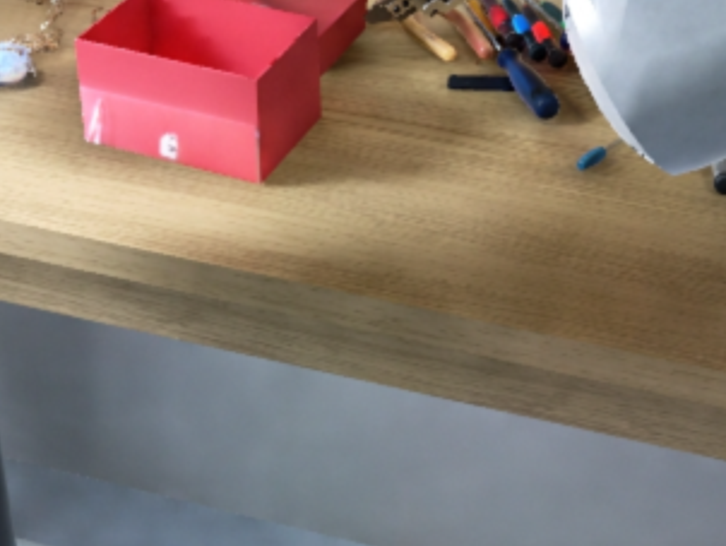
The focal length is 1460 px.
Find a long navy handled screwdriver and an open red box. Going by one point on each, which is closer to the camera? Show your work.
Long navy handled screwdriver: pixel (530, 78), depth ≈ 101.8 cm
Open red box: pixel (164, 80), depth ≈ 90.1 cm
Comparison: 90.1 < 101.8
Answer: open red box
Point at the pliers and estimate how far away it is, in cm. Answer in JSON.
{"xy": [486, 49], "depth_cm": 107.3}
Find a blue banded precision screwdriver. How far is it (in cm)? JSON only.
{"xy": [525, 25], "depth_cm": 110.3}
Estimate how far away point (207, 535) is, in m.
1.704
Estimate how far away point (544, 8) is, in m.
1.142
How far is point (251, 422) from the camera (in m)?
1.641
